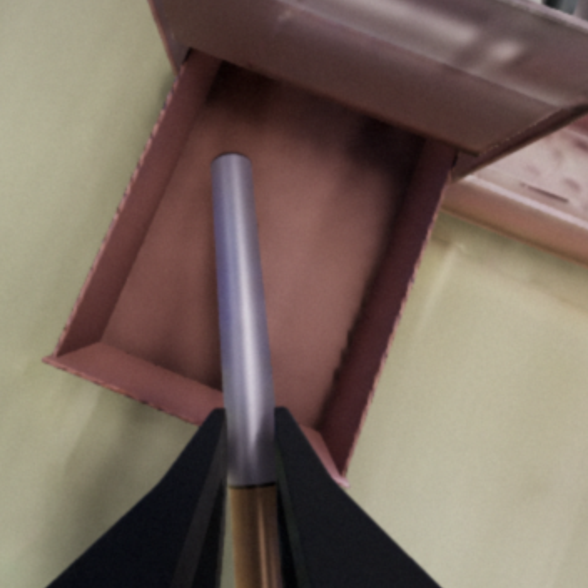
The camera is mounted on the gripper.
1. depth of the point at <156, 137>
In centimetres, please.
12.3
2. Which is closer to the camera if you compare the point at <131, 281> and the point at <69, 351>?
point at <69, 351>
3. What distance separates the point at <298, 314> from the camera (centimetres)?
16.4
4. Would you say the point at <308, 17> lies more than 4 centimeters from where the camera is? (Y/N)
Y.
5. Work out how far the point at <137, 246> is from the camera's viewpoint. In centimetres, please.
15.2
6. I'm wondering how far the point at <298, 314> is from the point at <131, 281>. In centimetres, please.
6.4
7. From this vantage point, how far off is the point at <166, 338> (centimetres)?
15.9
